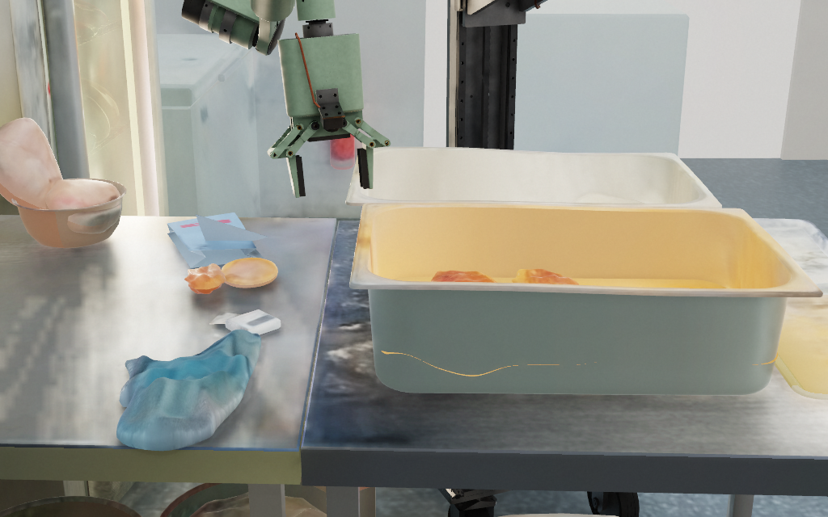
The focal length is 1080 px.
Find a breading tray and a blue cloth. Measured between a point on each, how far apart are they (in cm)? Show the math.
Breading tray: pixel (634, 335), depth ≈ 123.4 cm
Blue cloth: pixel (179, 401), depth ≈ 117.9 cm
Offset in the image plane ≈ 51.2 cm
Depth offset = 123.4 − 117.9 = 5.5 cm
Straight-line distance = √(offset in the image plane² + depth offset²) = √(51.2² + 5.5²) = 51.5 cm
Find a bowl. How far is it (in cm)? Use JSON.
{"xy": [42, 223], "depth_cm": 170.7}
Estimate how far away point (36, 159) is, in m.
1.754
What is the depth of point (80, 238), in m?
1.728
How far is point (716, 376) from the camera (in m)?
1.254
